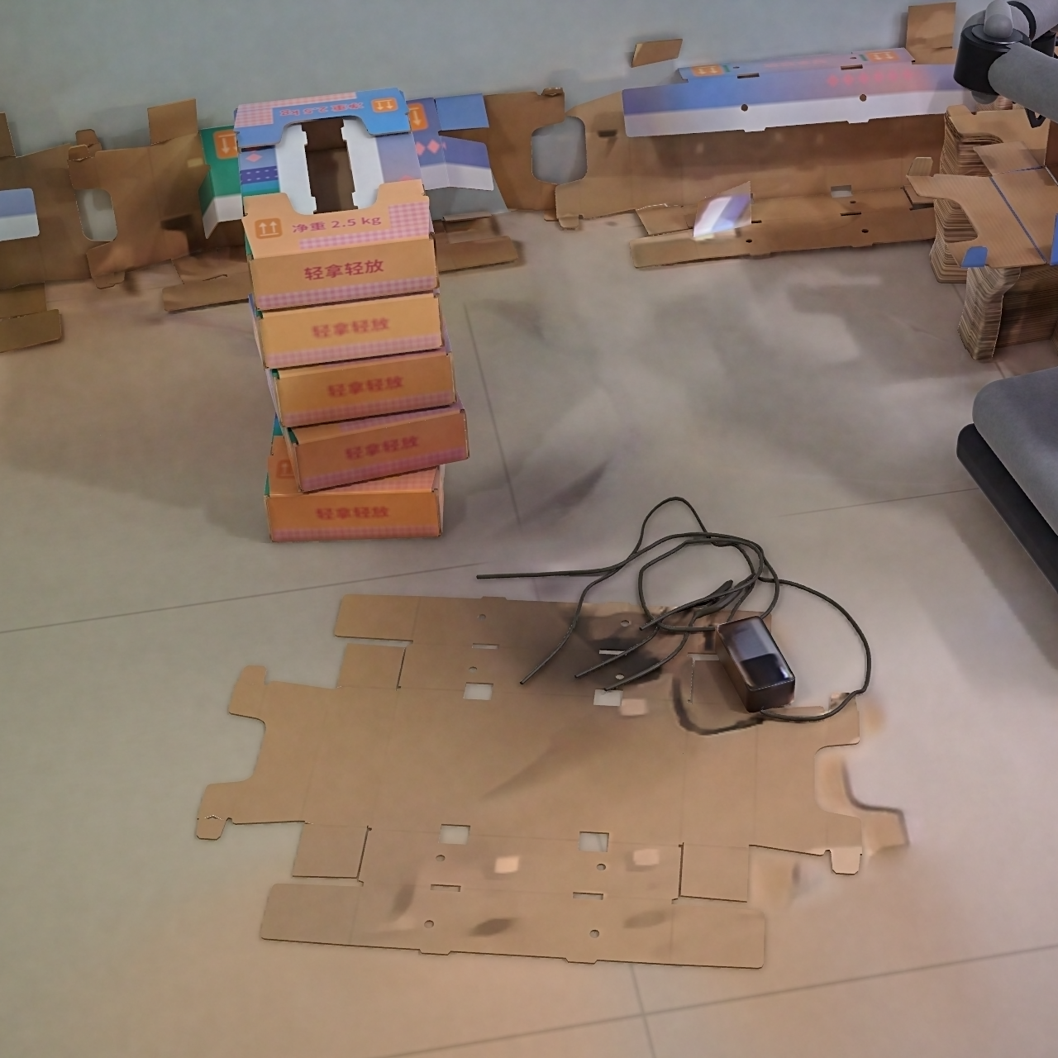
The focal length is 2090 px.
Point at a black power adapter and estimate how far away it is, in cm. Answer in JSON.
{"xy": [753, 640], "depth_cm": 278.5}
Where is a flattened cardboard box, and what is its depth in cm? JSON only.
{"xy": [592, 779], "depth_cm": 267.0}
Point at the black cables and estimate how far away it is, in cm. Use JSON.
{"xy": [730, 539], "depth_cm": 298.9}
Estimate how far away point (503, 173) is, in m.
3.614
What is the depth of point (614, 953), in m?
2.465
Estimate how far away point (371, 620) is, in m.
2.906
